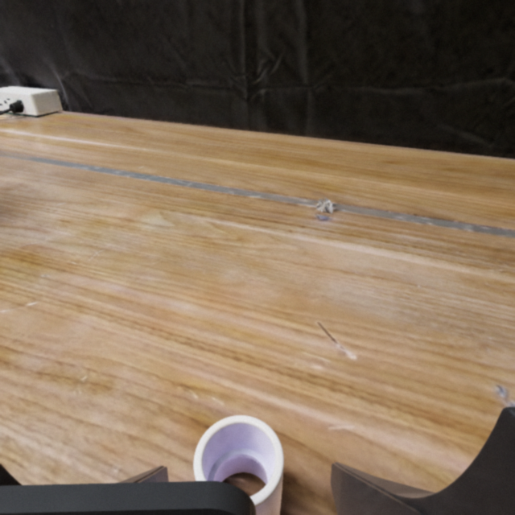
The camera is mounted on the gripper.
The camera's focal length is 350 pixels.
L/R offset to point column 157, row 256 from the tips? Reply in plain English. -> I'd say 84 millimetres to the left.
From the fingertips, how far forward (along the gripper axis) is the white connector? Reply in plain English. -> Close to 8 millimetres.
How far ahead of the fingertips, along the gripper's axis, is point column 157, row 256? Reply in plain English. -> Close to 194 millimetres.
How much should the hand move in the plane normal to the approach direction to point right at point column 90, row 265? Reply in plain English. -> Roughly 139 millimetres to the left and 26 millimetres up.
aligned with point column 223, row 295 within 38 millimetres? -> Yep.
